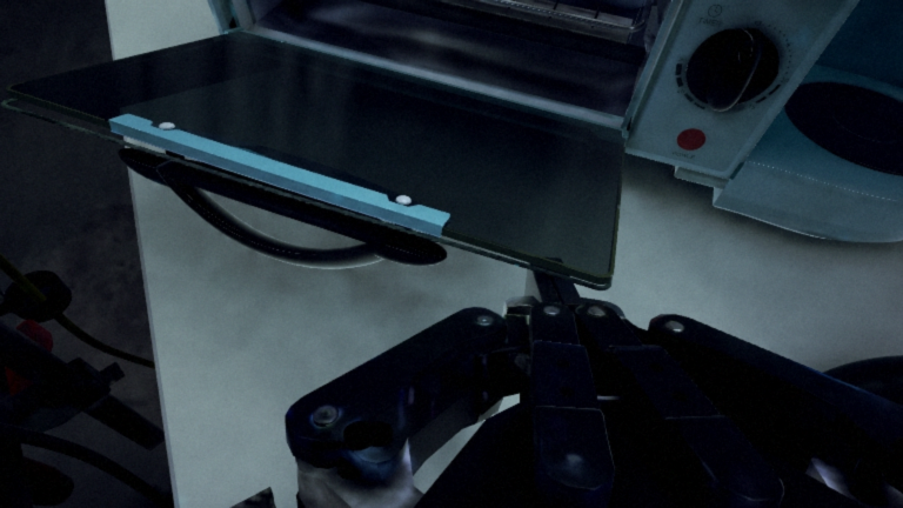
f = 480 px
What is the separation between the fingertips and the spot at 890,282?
219 millimetres, roughly.
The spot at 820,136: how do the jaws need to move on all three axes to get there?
Approximately 165 millimetres right, 35 millimetres up and 108 millimetres forward.
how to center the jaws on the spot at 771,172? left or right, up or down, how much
The move is 131 millimetres right and 20 millimetres up.
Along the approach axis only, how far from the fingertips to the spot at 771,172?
It's 88 millimetres.
